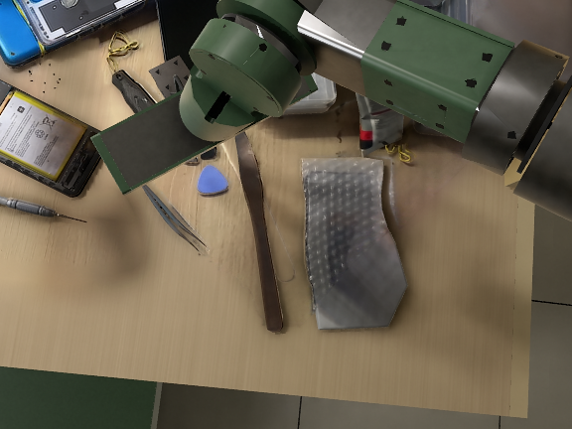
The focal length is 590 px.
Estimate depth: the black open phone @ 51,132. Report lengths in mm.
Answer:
Maybe 596 mm.
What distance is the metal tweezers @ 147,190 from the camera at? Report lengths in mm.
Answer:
Its depth is about 605 mm.
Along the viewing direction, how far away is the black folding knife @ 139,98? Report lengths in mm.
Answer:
I'd estimate 615 mm.
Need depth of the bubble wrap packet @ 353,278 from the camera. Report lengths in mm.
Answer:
610 mm.
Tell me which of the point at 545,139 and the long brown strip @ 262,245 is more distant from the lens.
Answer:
the long brown strip @ 262,245
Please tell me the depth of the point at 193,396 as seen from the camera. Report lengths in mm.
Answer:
The depth is 1318 mm.
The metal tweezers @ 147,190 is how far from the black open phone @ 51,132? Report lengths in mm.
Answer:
Looks like 113 mm.
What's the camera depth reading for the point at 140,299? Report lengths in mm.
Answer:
That's 591 mm.
